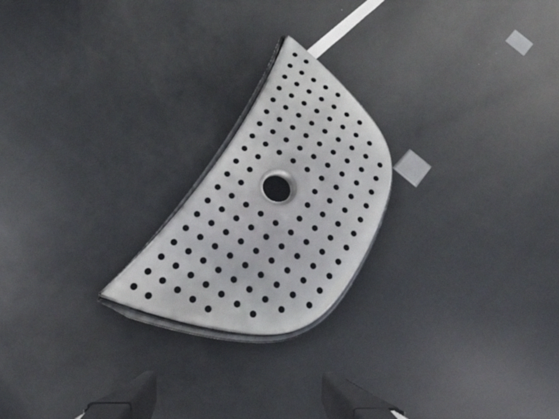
quick check: the perforated drip tray at (301,193) left or right of the tool tip
Answer:
right
Looking at the gripper, is the surface at (116,314) off to its left or its right?
Answer:
left
Relative to my fingertips, how far to the side is the surface at (171,271)?
Answer:
left 3.2 centimetres
which direction should the robot hand go, and how much, to face the surface at (182,117) straight on
Answer:
left 3.6 centimetres; up 10.8 centimetres
Check the wrist cam and decide if the hand goes up or down to aim at the surface at (171,271).
Answer:
up
